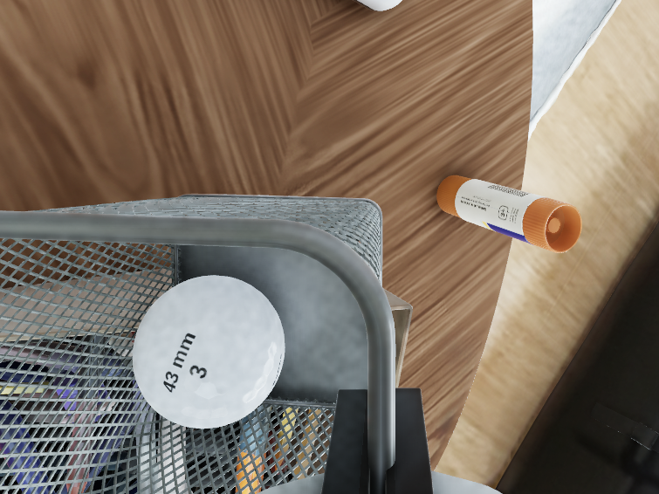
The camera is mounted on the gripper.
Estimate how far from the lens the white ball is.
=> Relative to the camera, the white ball sits at a depth of 17.1 cm.
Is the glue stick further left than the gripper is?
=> Nope
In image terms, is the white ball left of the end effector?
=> Yep
